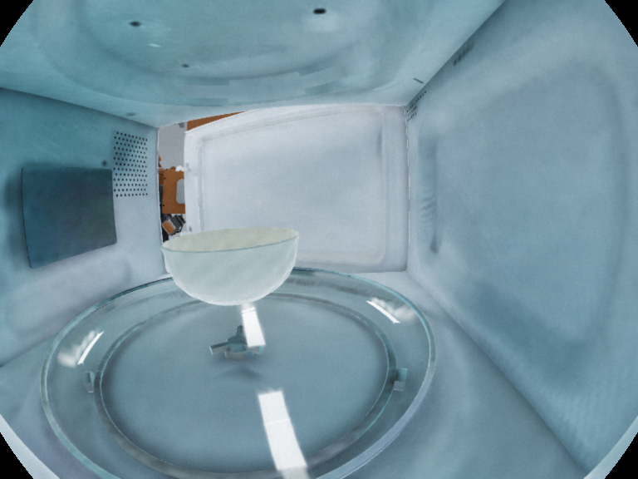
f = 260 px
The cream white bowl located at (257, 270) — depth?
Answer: 14.4 cm
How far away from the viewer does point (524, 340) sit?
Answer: 8.2 cm
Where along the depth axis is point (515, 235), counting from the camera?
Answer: 10.1 cm
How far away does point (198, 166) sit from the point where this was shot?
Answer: 36.3 cm
